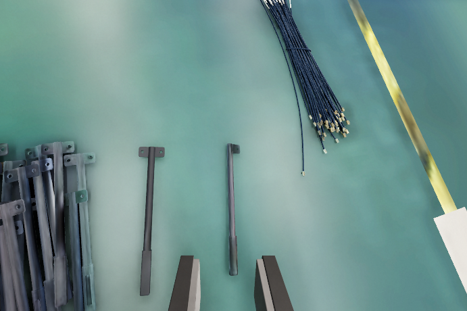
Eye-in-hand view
Prompt: The gripper tips — how far from the dark rod at pixel (145, 275)? Give it in cm. Use a full sentence.
Response: The distance from the fingertips to the dark rod at pixel (145, 275) is 5.3 cm.

Prompt: what's the side-to-side gap from the fingers to pixel (330, 306)
Give it in cm. Use a full sentence.
Response: Measured left/right from the fingertips, pixel (330, 306) sits 7.7 cm right.

Prompt: teleop check: sideways distance from claw to pixel (169, 140)? Give it in cm. Use a full sentence.
Response: Laterally, pixel (169, 140) lies away from the gripper tips by 4.1 cm left.

Prompt: Give the along-axis distance from the fingertip plane to pixel (169, 140). Give it in cm. Use a full sentence.
Response: In the gripper's forward direction, the gap from the tips to pixel (169, 140) measures 7.4 cm.

